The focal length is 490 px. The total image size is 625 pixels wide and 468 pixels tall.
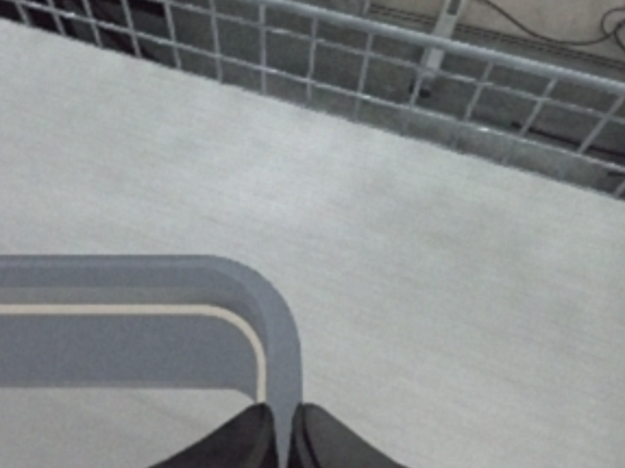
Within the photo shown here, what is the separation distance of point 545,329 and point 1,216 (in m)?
0.22

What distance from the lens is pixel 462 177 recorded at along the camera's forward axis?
22.6 cm

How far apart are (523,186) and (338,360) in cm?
11.6

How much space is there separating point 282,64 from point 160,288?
1385 mm

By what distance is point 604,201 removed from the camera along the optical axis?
8.82 inches

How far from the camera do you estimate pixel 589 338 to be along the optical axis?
0.631 ft

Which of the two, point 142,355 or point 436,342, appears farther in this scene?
point 436,342

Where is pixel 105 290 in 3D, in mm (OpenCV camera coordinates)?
(-44, 12, 103)

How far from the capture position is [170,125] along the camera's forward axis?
9.08 inches

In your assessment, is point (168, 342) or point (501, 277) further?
point (501, 277)

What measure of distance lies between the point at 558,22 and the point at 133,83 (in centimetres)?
167.9

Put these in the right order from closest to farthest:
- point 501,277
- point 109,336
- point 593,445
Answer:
point 109,336 < point 593,445 < point 501,277

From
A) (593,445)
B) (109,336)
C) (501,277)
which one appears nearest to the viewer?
(109,336)

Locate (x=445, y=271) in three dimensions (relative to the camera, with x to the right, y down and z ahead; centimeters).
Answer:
(5.2, 1.4, 20.2)

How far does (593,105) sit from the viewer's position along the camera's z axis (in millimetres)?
1376

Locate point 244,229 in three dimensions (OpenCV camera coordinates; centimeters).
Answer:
(-2.9, -0.3, 20.5)

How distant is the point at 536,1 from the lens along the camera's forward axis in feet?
5.27

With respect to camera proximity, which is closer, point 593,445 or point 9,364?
point 9,364

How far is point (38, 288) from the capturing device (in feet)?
0.33

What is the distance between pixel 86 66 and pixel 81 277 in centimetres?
19.5

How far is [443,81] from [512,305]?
1.31m

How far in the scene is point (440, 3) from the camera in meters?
1.57

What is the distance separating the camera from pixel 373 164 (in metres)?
0.23
